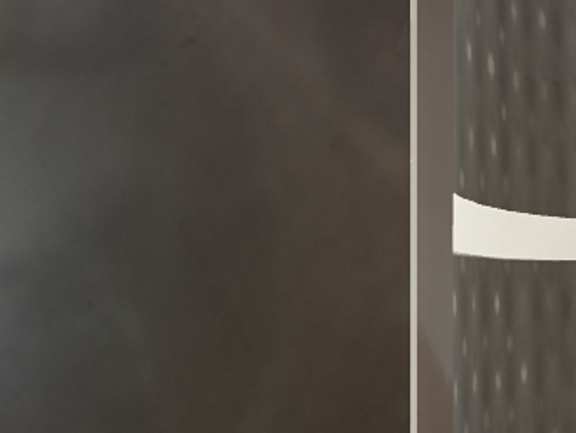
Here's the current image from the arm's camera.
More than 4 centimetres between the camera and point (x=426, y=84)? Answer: Yes
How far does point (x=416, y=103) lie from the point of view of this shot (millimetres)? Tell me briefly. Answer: Seen from the camera, point (x=416, y=103) lies at a depth of 81 millimetres.
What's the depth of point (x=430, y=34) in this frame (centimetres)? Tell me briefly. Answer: The camera sees point (x=430, y=34) at a depth of 8.1 centimetres.
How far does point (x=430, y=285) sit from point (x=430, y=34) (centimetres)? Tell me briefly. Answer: From point (x=430, y=34) to point (x=430, y=285) it is 1.4 centimetres.
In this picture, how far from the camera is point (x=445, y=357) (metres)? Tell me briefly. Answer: The distance from the camera to point (x=445, y=357) is 0.080 metres.
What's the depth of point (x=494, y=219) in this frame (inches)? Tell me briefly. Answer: Point (x=494, y=219) has a depth from the camera of 5.7 inches.
